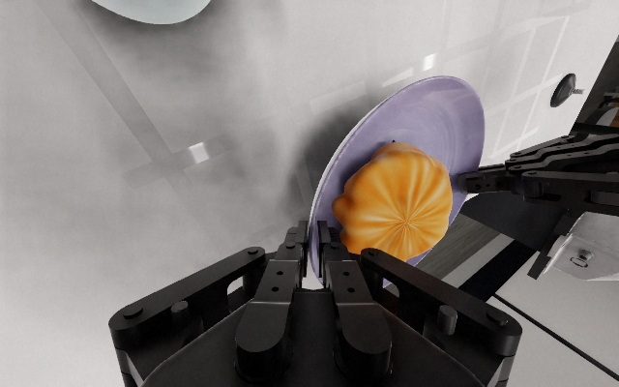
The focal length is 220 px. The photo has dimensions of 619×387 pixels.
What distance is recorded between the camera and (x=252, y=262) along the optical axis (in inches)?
3.87

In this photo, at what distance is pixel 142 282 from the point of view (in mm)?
167

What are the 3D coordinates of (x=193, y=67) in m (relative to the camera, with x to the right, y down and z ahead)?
(-0.067, -0.074, 0.126)

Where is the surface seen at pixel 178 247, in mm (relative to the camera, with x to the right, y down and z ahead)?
(-102, 42, 168)

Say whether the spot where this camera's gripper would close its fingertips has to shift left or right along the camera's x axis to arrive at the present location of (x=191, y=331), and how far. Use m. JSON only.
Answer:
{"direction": "left", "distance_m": 0.041}

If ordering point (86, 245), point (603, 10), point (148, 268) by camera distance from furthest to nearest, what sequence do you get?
point (603, 10)
point (148, 268)
point (86, 245)

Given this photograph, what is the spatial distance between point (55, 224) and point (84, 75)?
8.7 centimetres

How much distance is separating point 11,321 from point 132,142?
0.139 meters

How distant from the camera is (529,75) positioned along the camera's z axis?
31.8 centimetres

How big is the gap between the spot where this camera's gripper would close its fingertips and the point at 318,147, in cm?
8.3

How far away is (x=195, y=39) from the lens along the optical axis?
12.1 centimetres

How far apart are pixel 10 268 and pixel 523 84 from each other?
0.568 m

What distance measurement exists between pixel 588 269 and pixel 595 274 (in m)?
0.011

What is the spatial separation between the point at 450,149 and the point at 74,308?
335 millimetres

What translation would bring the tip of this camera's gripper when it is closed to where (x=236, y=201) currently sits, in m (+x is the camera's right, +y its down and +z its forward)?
(-0.062, -0.024, 0.026)

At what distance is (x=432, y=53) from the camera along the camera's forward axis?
0.687 feet

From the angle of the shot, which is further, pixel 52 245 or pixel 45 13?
pixel 52 245

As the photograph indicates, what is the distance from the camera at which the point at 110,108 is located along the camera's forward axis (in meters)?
0.116

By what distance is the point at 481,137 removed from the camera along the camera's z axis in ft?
0.646

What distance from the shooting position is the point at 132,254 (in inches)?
6.07

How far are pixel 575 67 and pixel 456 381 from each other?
0.616 metres

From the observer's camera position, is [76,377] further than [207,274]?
Yes

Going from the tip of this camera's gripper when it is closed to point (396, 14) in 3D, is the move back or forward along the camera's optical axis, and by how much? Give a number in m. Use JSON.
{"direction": "forward", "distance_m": 0.024}

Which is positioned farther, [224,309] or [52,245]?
[52,245]

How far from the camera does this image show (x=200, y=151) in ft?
0.481

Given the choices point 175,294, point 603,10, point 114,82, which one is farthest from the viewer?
point 603,10

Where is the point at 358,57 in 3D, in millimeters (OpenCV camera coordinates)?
(39, -109, 173)
